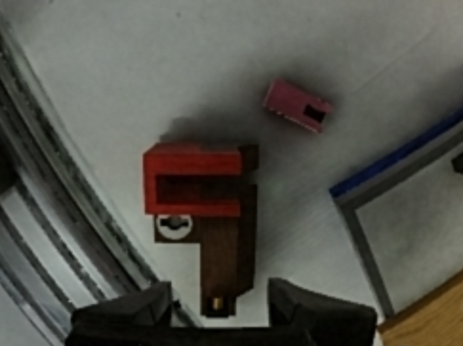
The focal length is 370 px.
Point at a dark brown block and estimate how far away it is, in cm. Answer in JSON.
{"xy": [220, 288], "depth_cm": 22.8}
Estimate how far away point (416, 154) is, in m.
0.192
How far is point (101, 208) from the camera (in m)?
0.289
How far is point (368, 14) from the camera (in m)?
0.252
